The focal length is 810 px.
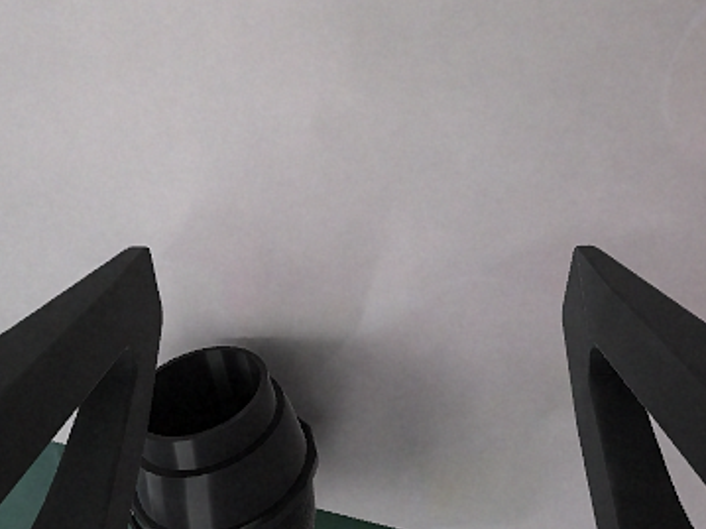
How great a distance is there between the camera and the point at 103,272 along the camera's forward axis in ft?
0.341

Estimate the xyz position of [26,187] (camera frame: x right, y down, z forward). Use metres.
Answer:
(-0.084, -0.020, 0.210)

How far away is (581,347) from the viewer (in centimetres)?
11.2

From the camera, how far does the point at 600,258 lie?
0.353ft

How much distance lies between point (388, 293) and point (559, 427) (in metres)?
0.069

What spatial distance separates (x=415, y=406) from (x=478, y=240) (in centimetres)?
6.1

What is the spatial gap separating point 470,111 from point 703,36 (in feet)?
0.171

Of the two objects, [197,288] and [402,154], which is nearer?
[402,154]

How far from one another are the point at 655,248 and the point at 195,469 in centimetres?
12.7

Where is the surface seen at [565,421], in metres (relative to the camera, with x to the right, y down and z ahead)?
(0.062, 0.046, 0.240)

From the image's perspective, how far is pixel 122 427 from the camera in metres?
0.106

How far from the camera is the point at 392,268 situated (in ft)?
0.703

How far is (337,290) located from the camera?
0.220 m

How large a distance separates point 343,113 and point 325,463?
12.1 cm

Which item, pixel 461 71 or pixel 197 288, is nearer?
pixel 461 71

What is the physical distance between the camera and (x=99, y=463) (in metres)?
0.104

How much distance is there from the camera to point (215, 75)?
18.7cm

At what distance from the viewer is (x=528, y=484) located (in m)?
0.257

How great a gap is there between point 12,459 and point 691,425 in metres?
0.063

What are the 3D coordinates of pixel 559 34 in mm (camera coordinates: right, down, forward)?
(45, -50, 174)
